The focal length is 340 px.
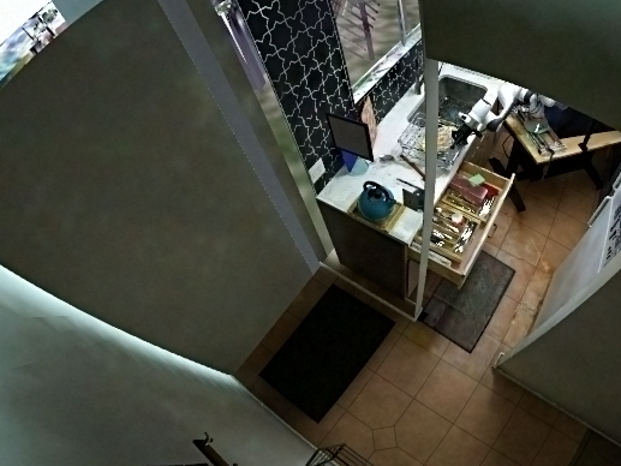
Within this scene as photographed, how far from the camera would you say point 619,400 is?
1.143m

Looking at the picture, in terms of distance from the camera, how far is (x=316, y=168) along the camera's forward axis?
1.970 meters

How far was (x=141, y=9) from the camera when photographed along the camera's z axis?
938 millimetres

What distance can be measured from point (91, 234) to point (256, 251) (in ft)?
3.542

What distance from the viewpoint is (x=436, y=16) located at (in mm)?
629

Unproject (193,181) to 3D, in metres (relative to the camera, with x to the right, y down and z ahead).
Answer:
(-0.531, -0.238, 1.506)

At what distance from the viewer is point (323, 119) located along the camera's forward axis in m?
1.824

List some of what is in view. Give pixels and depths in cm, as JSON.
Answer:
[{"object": "cutlery trays", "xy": [445, 199], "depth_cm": 204.3}, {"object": "drawer", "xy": [464, 270], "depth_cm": 167.9}, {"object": "blue kettle", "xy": [365, 207], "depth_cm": 182.3}, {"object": "cutlery tray", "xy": [442, 250], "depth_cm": 187.5}]

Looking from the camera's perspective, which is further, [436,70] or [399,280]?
[399,280]

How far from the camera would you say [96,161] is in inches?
42.68

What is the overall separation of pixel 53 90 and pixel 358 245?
192.9 cm

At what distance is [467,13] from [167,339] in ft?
6.506

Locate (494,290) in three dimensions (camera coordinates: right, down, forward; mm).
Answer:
(1436, 425, 2400)

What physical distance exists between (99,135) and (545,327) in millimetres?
2054

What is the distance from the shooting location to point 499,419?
190.2 centimetres

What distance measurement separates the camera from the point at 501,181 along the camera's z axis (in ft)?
6.528

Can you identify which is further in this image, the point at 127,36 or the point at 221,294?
the point at 221,294

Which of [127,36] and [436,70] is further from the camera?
[127,36]
